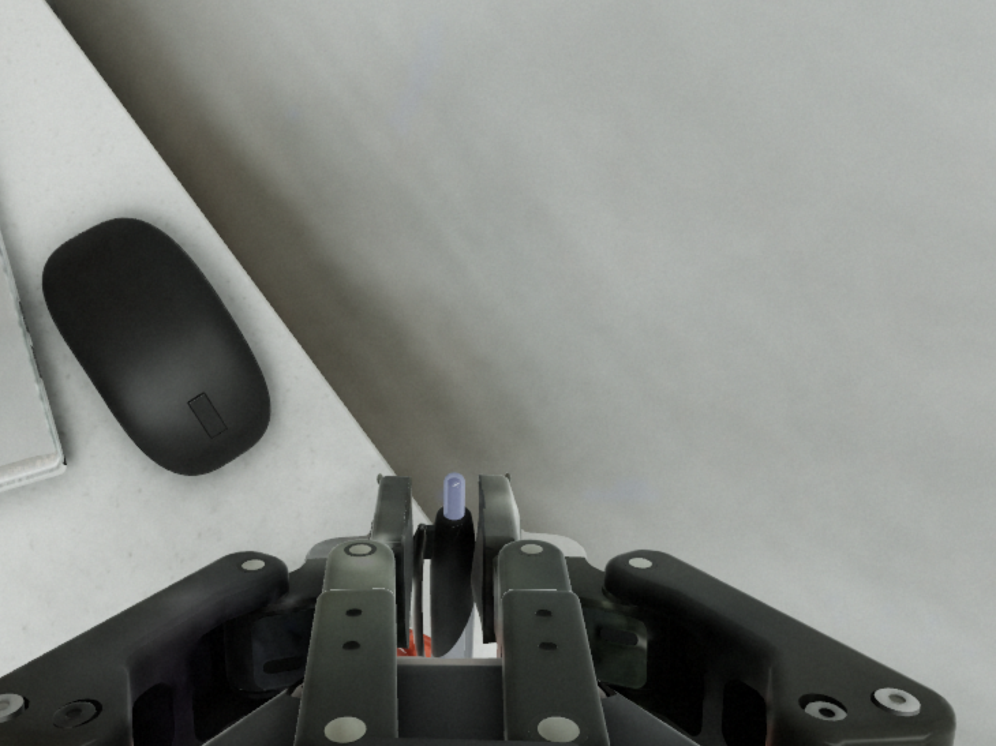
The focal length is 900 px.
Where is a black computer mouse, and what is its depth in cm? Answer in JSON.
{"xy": [171, 409], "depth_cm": 36.4}
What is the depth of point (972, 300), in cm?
18.4
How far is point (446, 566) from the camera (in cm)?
19.7
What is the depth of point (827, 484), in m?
0.265
